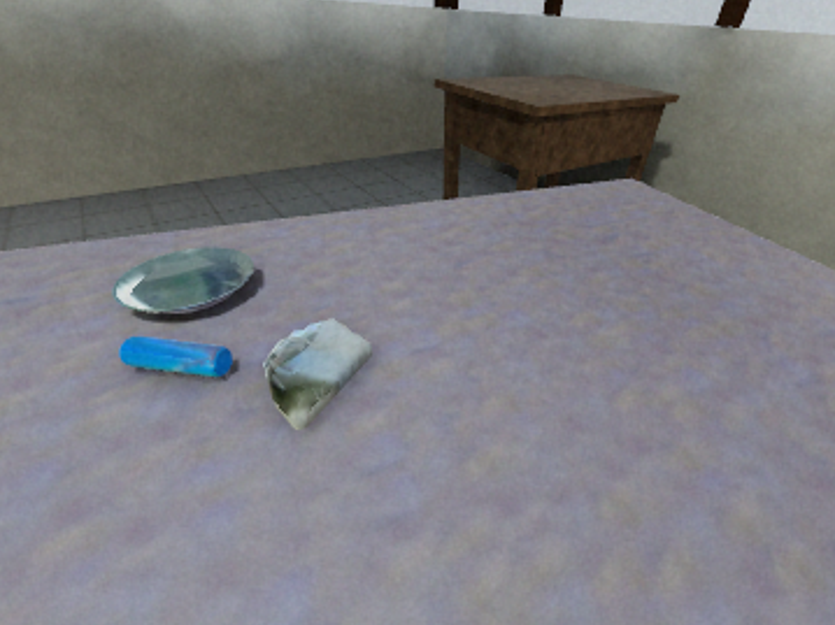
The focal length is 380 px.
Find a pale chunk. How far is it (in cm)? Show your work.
Location: (298, 363)
Opposite edges: (274, 402), (348, 328)
Size in pixels = √((348 − 274)² + (402 − 328)²) = 105 px
True size ≈ 6.3 cm
Distance from the camera = focal length × true size ÷ size in pixels = 380 × 6.3 ÷ 105 = 22.8 cm
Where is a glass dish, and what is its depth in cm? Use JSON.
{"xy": [177, 273], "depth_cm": 29.9}
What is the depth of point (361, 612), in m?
0.141
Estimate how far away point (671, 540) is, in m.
0.167
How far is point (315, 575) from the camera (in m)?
0.149
